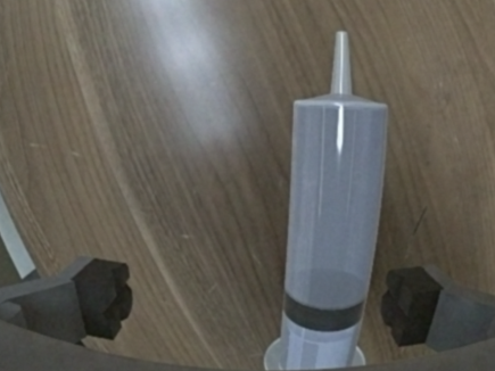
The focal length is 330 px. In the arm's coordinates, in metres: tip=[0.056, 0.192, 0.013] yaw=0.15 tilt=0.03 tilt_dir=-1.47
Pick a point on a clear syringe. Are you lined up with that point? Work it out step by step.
Clear syringe: pixel (330, 155)
Spot straight below the gripper: (258, 194)
Error right in the image ≈ 0.030 m
Error up in the image ≈ 0.032 m
Image right, in the arm's axes = (cos(yaw), sin(yaw)) = (cos(0.15), sin(0.15)) = (0.989, 0.149)
Image up, in the arm's axes = (-sin(yaw), cos(yaw)) = (-0.149, 0.989)
Move = error right * image right + error up * image up = 0.030 * (0.989, 0.149) + 0.032 * (-0.149, 0.989) = (0.025, 0.036) m
New position = tip + move = (0.056, 0.192) + (0.025, 0.036) = (0.081, 0.228) m
Length of the move = sqrt(0.025^2 + 0.036^2) = 0.044 m
Lined up (within 0.02 m)? 0.044 >= 0.02, so no
